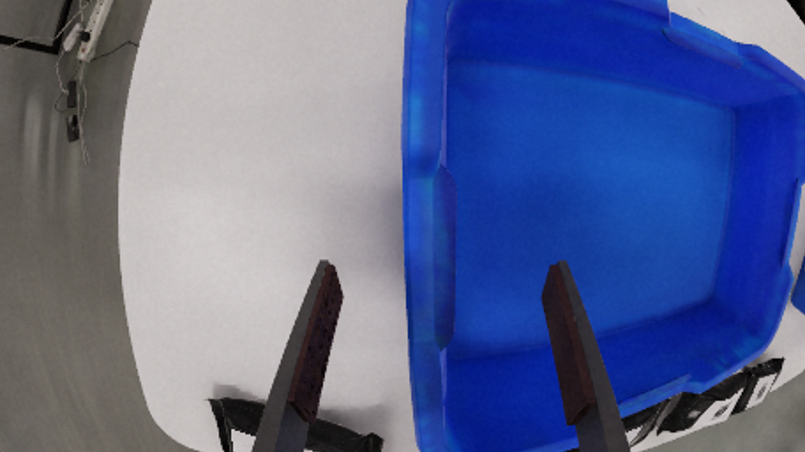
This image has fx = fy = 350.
Q1. Which way is the point at (x=692, y=23) from the fingertips, left or right, and how far?
A1. Right: 13.0 centimetres

Q2. how far in front of the tool tip is the point at (x=692, y=23), along the approach
A2. 8.1 centimetres

Q3. Sideways, where's the point at (x=569, y=11) compared to the fingertips?
A3. Right: 5.4 centimetres

Q4. Approach-axis distance from fingertips to the point at (x=569, y=11), please.
A4. 6.6 centimetres

